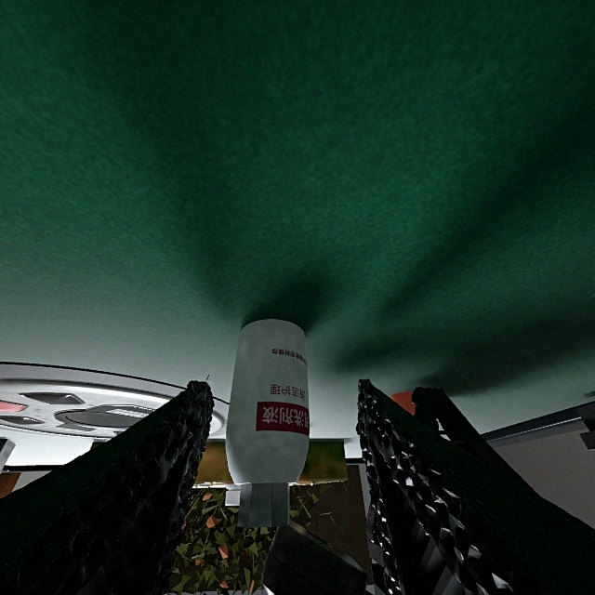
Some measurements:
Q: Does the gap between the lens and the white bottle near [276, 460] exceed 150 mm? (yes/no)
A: no
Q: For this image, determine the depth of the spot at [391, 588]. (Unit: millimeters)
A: Estimated at 63 mm.
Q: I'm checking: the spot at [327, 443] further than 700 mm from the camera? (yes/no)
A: no
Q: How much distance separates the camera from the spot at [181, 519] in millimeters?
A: Estimated at 71 mm.
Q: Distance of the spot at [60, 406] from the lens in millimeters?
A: The camera is 180 mm from the spot at [60, 406].
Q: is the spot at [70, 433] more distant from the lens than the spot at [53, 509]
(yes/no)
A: yes
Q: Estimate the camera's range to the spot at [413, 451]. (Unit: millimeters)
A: The camera is 54 mm from the spot at [413, 451].
